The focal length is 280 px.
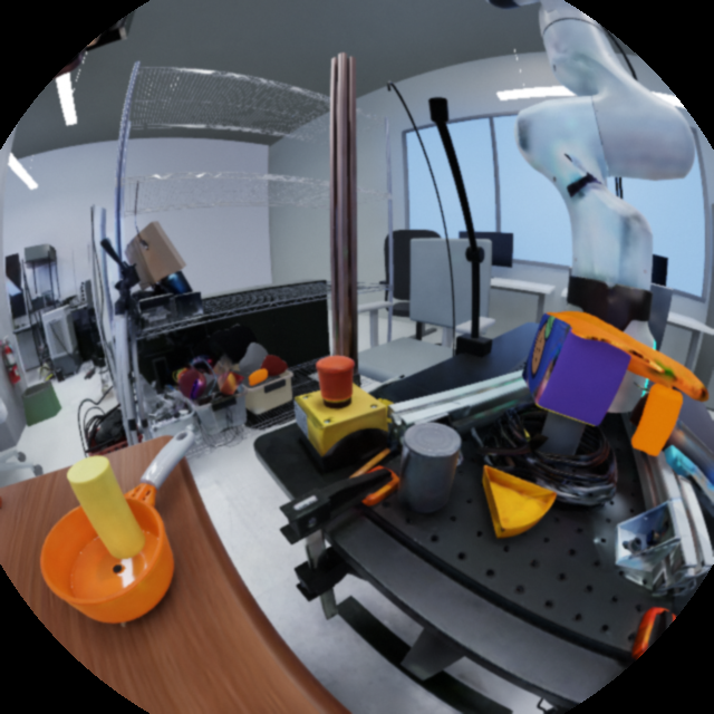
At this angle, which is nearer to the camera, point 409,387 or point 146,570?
point 146,570

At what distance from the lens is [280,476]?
0.840 ft

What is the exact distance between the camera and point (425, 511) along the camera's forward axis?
0.643 ft

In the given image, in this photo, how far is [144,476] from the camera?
14.1cm

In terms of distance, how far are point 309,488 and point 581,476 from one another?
241 mm

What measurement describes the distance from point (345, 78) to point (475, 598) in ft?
1.821

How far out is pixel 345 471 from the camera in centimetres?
26.6

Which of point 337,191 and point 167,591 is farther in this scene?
point 337,191

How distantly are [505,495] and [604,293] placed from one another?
229mm

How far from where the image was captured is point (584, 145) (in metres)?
0.179

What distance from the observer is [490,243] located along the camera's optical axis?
107.3cm

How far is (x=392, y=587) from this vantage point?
0.481 ft

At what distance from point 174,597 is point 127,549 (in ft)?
0.134

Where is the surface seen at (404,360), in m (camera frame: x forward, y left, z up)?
(1.167, -0.197, -0.016)

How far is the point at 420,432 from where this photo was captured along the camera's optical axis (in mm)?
205

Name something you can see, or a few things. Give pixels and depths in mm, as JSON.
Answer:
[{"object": "black clamp", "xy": [344, 495], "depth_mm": 198}, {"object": "yellow block", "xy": [104, 518], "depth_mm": 93}, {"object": "yellow orange wedge tray", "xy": [514, 514], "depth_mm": 177}, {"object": "purple box", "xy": [581, 392], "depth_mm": 175}, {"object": "orange toy frying pan", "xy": [143, 579], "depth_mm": 74}, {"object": "emergency stop button", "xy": [336, 428], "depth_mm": 255}]

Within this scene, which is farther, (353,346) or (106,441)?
(106,441)

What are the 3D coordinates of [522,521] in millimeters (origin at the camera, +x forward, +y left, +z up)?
(170, -129, -128)
